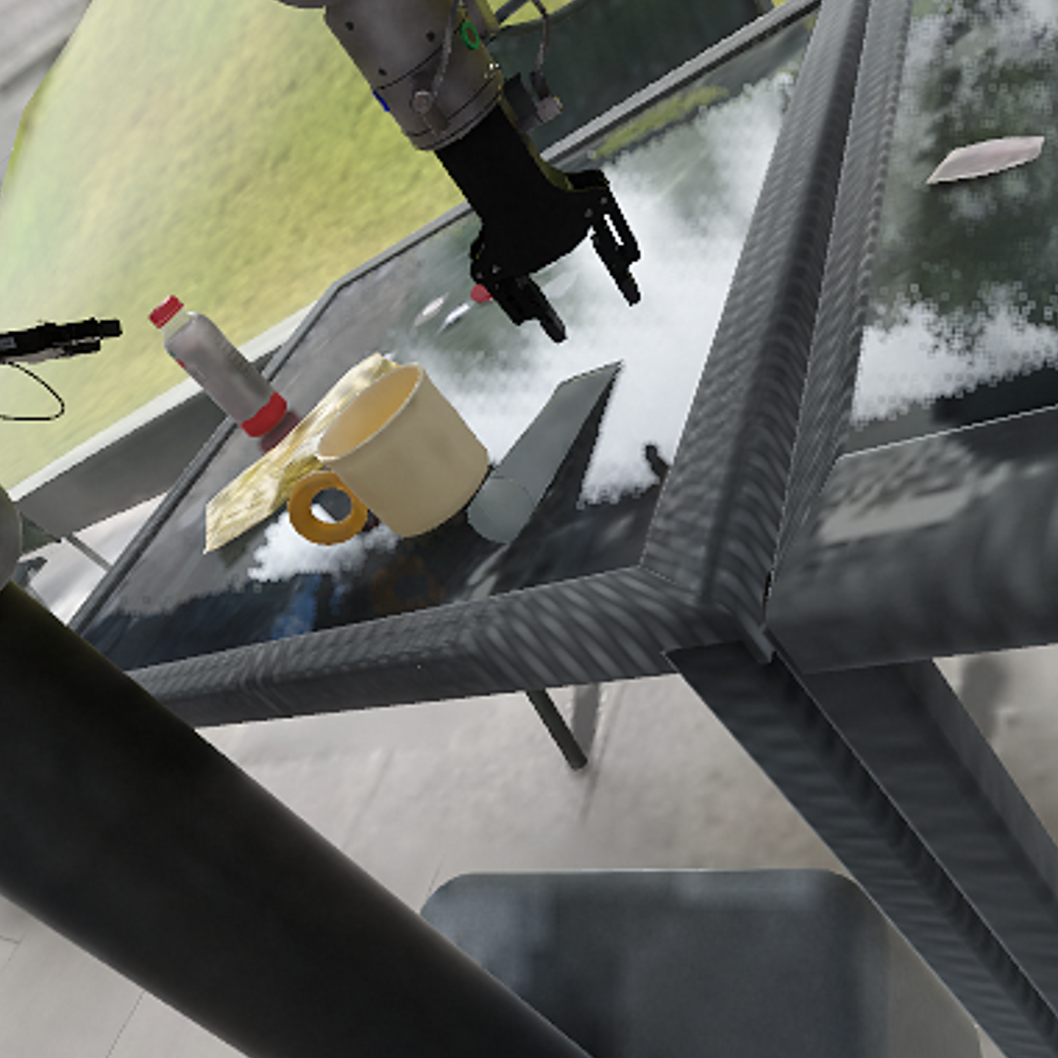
The breadth of the cream mug is about five inches.
The camera is separated from the grey cream tube @ x=538, y=469 by twenty-two inches.
